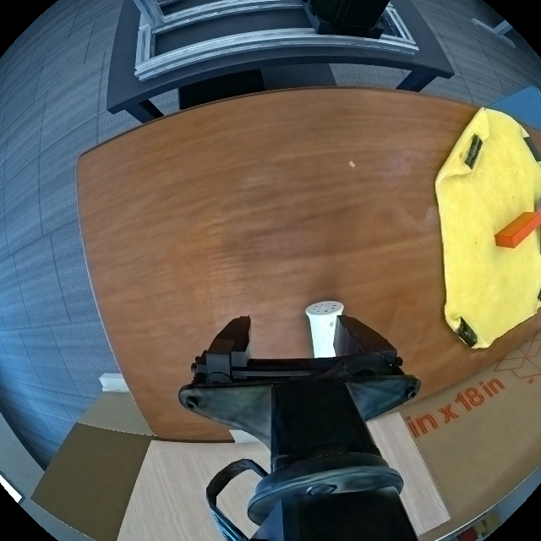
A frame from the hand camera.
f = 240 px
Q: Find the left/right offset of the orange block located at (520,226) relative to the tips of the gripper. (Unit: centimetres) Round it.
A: Right 26 centimetres
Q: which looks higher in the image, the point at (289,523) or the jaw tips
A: The jaw tips
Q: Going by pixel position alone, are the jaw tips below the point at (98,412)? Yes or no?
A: No
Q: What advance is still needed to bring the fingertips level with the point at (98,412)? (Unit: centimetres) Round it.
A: About 9 centimetres
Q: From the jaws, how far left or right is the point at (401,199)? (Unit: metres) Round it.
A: Right 0.10 metres
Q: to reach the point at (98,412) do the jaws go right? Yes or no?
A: No
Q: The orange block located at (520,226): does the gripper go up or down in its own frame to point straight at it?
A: Up
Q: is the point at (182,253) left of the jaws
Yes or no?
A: Yes
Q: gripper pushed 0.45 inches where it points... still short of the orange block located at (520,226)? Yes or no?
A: Yes
